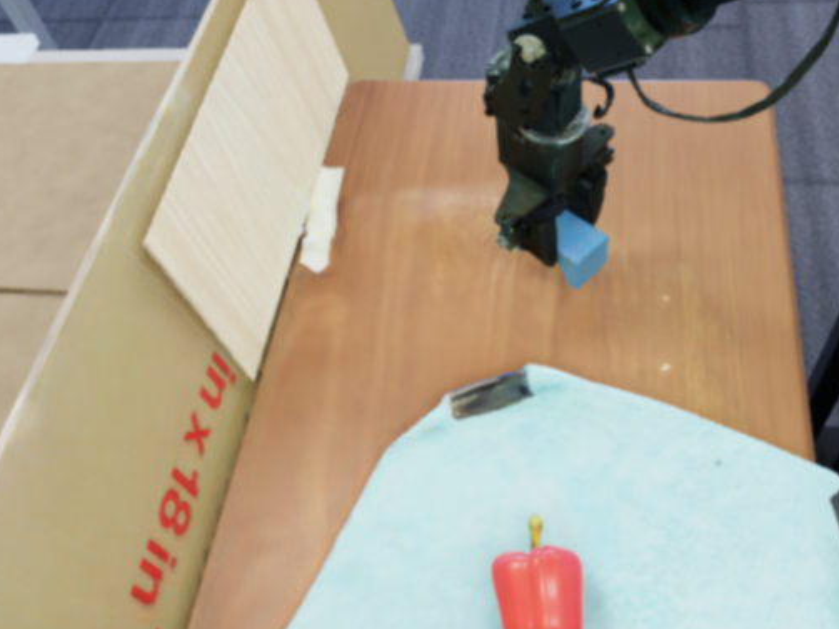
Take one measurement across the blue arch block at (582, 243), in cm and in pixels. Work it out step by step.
Physical size ≈ 4.2 cm
Opposite edges: (581, 218), (584, 283)
Apparent size = √((584 - 581)² + (283 - 218)²) = 65 px
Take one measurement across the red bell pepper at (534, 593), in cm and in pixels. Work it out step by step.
Physical size ≈ 4.4 cm
Opposite edges: (495, 599), (582, 588)
Apparent size = √((582 - 495)² + (599 - 588)²) = 88 px
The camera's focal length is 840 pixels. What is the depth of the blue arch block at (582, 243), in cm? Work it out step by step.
Depth = focal length × physical size / apparent size = 840 × 4.2 / 65 = 54.3 cm
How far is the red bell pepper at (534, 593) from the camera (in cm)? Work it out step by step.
Depth = focal length × physical size / apparent size = 840 × 4.4 / 88 = 42.0 cm
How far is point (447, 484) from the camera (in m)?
0.508
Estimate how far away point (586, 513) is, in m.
0.483
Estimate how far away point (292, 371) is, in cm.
57.7
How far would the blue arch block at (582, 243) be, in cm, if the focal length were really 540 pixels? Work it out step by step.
Depth = focal length × physical size / apparent size = 540 × 4.2 / 65 = 34.9 cm
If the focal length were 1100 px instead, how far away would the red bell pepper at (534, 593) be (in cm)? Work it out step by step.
Depth = focal length × physical size / apparent size = 1100 × 4.4 / 88 = 55.0 cm
